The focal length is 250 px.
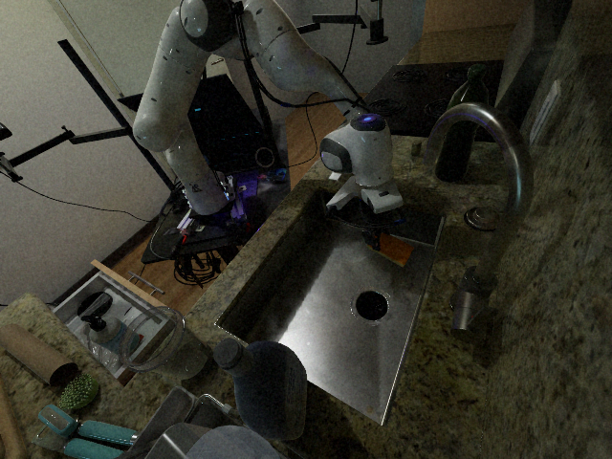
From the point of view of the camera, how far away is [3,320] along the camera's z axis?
71.0 centimetres

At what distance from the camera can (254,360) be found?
0.280 meters

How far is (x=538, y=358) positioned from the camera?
0.278m

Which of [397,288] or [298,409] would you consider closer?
[298,409]

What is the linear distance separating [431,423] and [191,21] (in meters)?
0.844

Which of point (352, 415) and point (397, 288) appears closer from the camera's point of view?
point (352, 415)

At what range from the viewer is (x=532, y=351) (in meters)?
0.298

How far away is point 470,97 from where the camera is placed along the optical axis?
1.917 ft

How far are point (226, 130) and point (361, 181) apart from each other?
95.6cm

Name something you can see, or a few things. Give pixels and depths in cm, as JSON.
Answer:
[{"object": "brown paper roll", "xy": [59, 373], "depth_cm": 56.5}, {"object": "blue bottle", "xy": [264, 365], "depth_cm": 29.3}, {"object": "tap", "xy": [465, 293], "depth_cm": 43.6}, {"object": "drawer", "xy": [120, 286], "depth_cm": 81.7}, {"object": "orange sponge", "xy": [387, 249], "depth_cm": 70.5}, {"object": "clear drinking cup", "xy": [166, 330], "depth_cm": 48.5}]

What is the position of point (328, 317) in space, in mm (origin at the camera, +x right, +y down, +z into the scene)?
(63, 247, 701)

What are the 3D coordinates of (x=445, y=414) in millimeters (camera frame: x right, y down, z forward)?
(219, 291, 395)

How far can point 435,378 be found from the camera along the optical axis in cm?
42.9

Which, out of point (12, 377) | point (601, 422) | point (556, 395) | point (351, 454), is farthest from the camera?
point (12, 377)

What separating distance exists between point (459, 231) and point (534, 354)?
1.232 feet

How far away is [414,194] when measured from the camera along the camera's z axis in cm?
73.8

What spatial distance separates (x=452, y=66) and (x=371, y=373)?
4.973 feet

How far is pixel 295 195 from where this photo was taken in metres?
0.844
